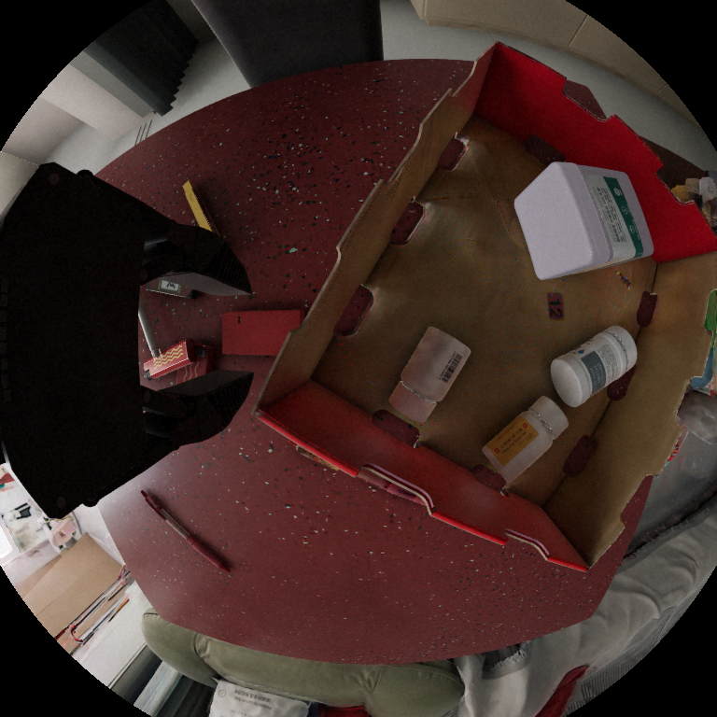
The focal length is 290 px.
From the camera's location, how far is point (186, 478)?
244 millimetres

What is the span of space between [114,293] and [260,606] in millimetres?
397

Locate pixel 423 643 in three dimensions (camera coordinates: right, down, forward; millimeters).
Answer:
(88, 385, 240)

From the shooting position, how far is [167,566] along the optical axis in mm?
266

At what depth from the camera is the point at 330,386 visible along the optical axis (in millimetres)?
214

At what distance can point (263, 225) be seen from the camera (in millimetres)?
215

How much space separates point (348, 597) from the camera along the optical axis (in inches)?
9.40

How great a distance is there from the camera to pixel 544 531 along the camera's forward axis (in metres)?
0.15

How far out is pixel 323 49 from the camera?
180mm

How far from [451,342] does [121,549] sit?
22.21 inches

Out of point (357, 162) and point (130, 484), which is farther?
point (130, 484)

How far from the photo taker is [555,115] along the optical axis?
0.413 ft

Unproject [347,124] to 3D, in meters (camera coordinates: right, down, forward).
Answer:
(-0.010, -0.212, 0.198)

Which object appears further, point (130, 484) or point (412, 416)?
point (130, 484)

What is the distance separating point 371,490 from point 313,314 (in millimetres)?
163

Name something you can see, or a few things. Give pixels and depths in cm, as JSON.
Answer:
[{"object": "yellow label pill bottle", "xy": [535, 432], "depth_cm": 16.9}, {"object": "small white pill bottle", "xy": [435, 349], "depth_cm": 17.3}, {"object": "white plastic container", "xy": [611, 204], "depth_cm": 11.3}, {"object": "large white pill bottle", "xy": [566, 372], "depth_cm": 17.0}]

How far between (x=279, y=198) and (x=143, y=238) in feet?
0.59

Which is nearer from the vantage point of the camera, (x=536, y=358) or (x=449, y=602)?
(x=536, y=358)
